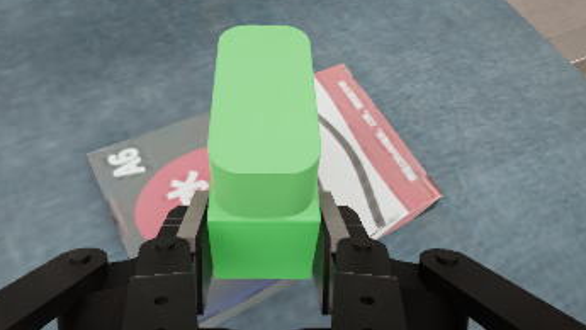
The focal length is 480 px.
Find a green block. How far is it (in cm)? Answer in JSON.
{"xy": [269, 87], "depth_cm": 13.5}
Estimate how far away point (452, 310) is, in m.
0.104
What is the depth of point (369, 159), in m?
0.249
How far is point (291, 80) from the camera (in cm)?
13.7
